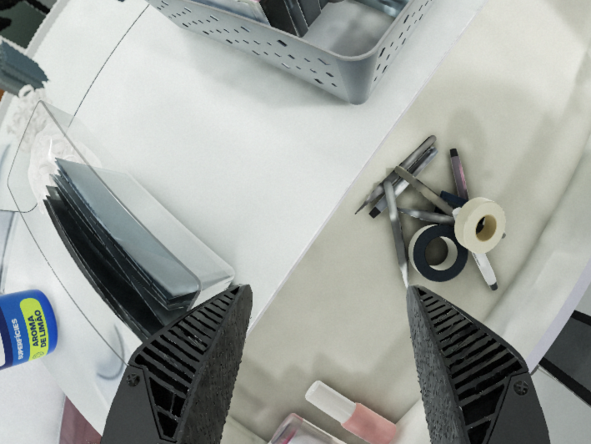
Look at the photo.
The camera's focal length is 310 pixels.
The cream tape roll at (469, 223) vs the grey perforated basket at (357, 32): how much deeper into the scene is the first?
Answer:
1.5in.
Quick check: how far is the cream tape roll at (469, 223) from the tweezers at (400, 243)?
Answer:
3.2in.
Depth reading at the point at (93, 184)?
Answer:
6.4in.
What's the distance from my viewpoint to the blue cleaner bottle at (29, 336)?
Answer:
8.2in.
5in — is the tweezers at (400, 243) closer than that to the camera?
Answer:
No.
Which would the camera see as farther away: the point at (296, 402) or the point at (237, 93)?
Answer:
The point at (296, 402).
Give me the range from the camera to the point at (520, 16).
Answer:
10.6in.
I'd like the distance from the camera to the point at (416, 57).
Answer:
6.9in.
